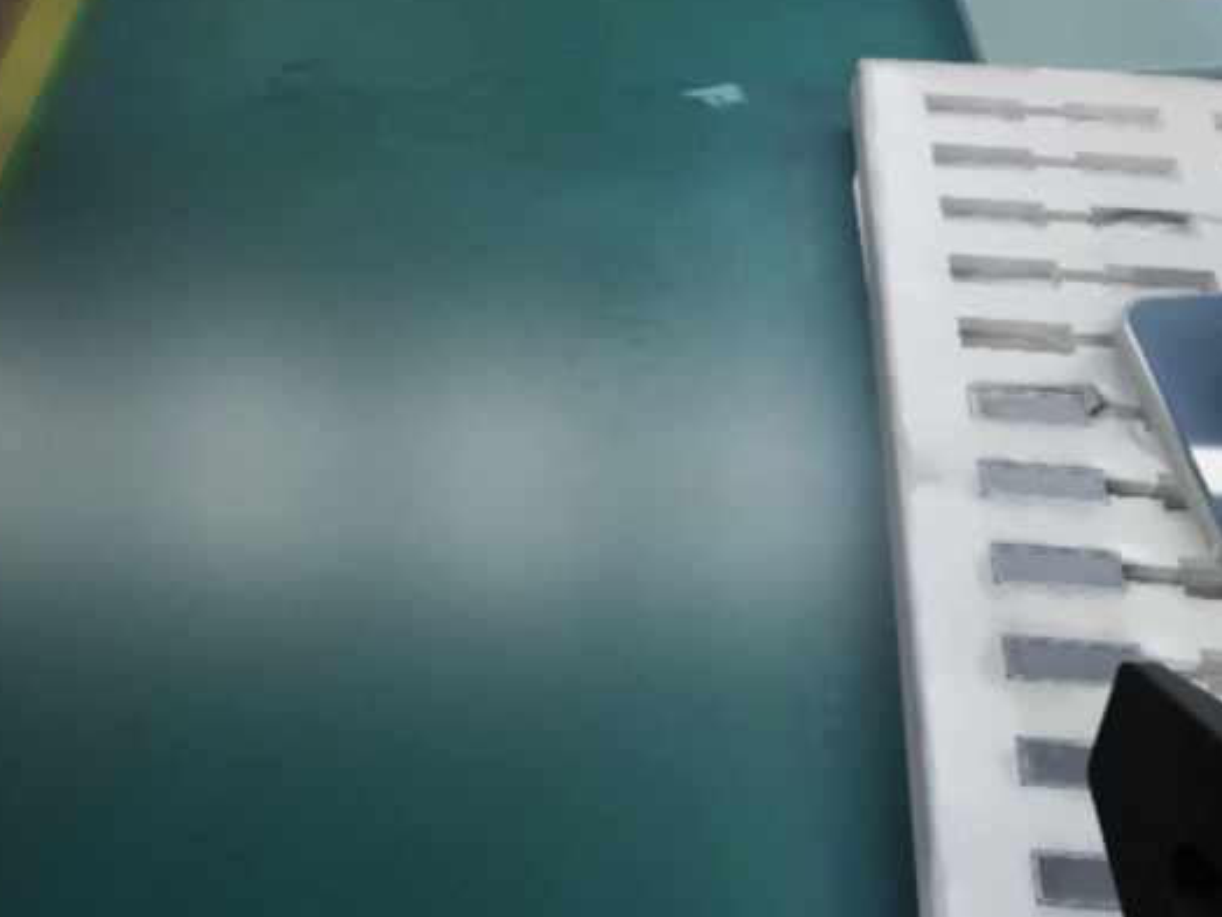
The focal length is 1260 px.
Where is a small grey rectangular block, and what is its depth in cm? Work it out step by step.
Location: (1094, 493)
Endpoints: (979, 479), (1105, 488)
Size in the image = √((1105 − 979)² + (488 − 479)²) = 126 px
Actual size ≈ 2.6 cm
Distance = focal length × actual size / size in the image = 1260 × 2.6 / 126 = 26.0 cm
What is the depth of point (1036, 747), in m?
0.226
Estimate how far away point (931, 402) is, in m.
0.272
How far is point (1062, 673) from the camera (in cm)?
23.5
